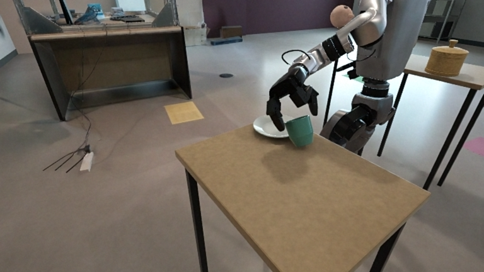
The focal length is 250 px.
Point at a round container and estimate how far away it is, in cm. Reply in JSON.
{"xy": [442, 60], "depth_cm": 110.2}
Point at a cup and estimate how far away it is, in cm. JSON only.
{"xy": [302, 130], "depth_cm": 59.2}
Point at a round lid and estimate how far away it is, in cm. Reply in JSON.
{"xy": [449, 49], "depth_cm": 109.3}
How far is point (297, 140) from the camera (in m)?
0.603
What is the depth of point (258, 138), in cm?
67.1
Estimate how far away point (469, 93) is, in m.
1.069
